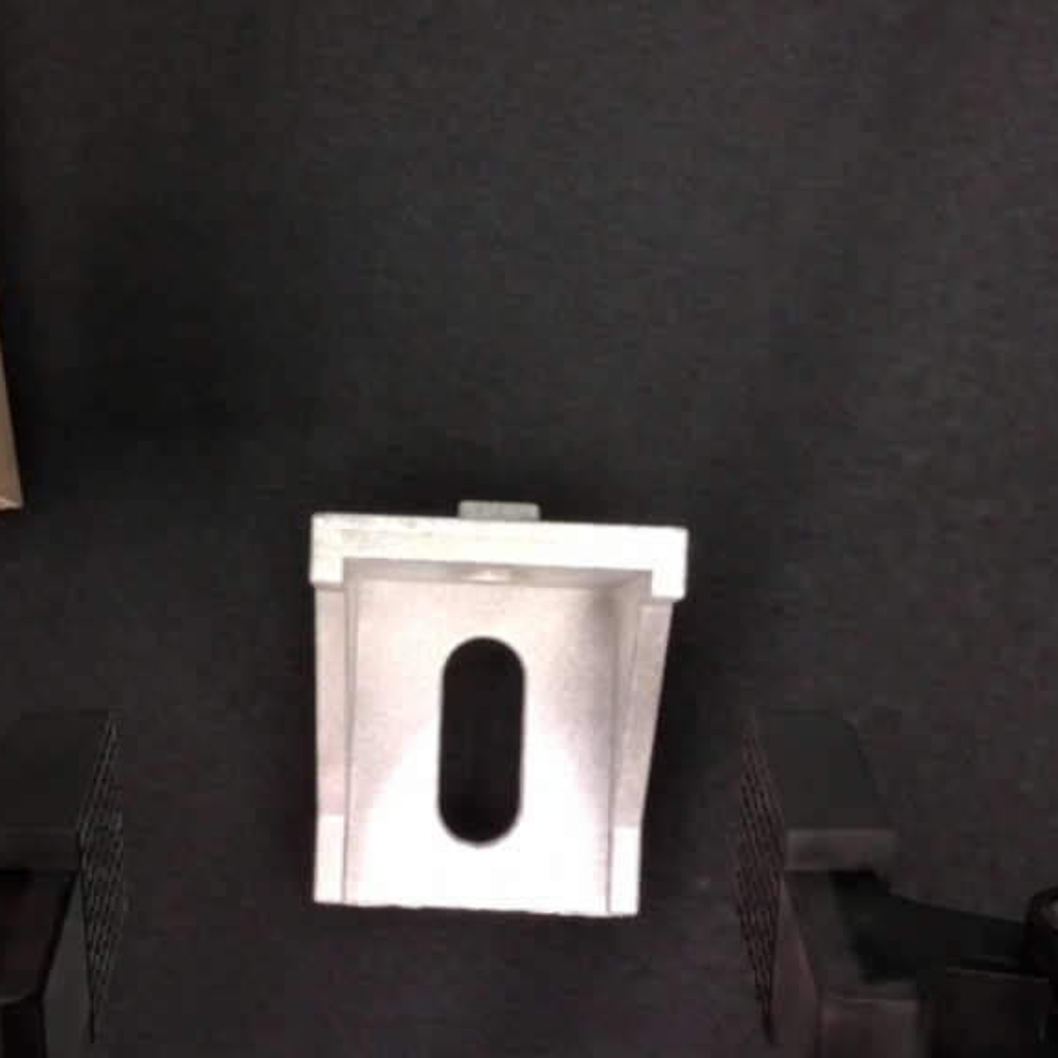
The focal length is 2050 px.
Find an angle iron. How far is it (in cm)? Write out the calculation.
Location: (439, 586)
Opposite edges: (316, 698), (657, 714)
Size in the image = sqrt((657 - 316)**2 + (714 - 698)**2) = 341 px
Real size ~ 3.5 cm
Depth = focal length * real size / size in the image = 2050 * 3.5 / 341 = 21.0 cm
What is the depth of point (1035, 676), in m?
0.229
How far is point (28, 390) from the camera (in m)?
0.232
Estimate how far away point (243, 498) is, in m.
0.231
